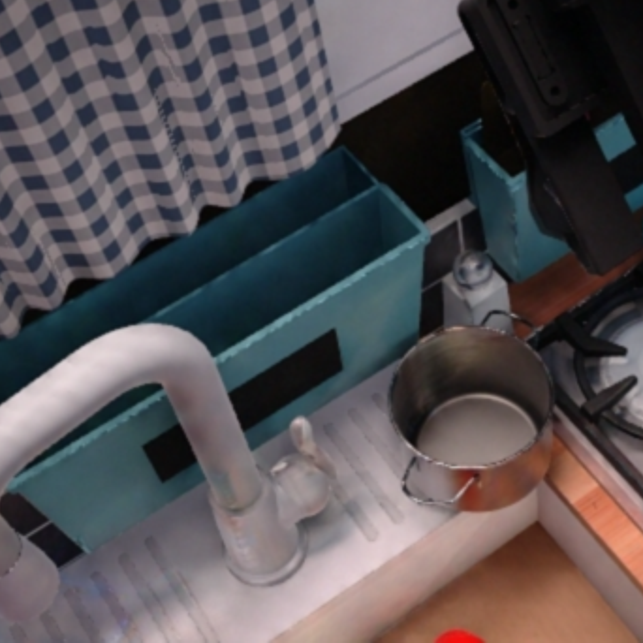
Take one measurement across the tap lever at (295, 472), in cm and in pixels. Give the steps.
Actual size ≈ 3.1 cm
Edge pixels: (278, 484), (325, 453)
Size in pixels = √((325 - 278)² + (484 - 453)²) = 56 px
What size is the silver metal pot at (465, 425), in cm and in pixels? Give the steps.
Actual size ≈ 10.8 cm
Edge pixels: (459, 327), (490, 511)
Size in pixels = √((490 - 459)² + (511 - 327)²) = 187 px
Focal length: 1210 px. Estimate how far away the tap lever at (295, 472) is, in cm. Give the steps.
Depth = focal length × actual size / size in pixels = 1210 × 3.1 / 56 = 67.0 cm
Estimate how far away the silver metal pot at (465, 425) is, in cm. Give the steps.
Depth = focal length × actual size / size in pixels = 1210 × 10.8 / 187 = 69.9 cm
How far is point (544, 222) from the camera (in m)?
0.46
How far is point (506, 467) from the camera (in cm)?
66.4
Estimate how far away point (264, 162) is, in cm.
58.1
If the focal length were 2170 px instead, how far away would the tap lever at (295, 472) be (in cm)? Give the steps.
Depth = focal length × actual size / size in pixels = 2170 × 3.1 / 56 = 120.1 cm
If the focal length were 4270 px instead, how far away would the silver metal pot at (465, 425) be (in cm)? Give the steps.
Depth = focal length × actual size / size in pixels = 4270 × 10.8 / 187 = 246.6 cm
